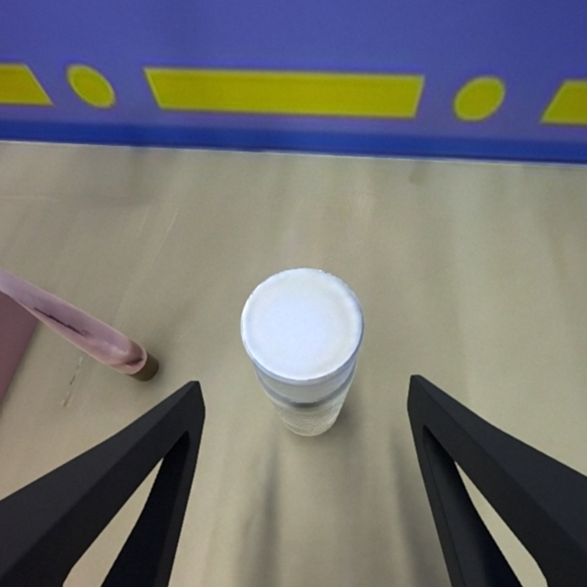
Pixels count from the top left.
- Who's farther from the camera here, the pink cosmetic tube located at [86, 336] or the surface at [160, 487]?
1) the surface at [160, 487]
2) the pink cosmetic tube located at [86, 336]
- 2
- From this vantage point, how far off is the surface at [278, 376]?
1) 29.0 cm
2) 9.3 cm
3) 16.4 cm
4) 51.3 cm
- 2
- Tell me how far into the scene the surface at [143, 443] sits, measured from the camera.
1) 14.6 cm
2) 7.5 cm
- 2
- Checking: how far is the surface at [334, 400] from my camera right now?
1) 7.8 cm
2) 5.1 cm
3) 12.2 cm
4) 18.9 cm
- 3
